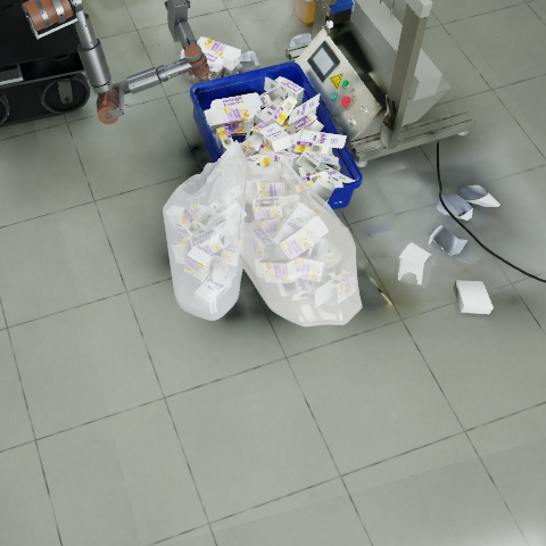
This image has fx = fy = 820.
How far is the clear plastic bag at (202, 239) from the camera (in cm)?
264.2
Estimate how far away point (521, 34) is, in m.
3.325
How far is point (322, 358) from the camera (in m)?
2.526
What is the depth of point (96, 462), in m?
2.353
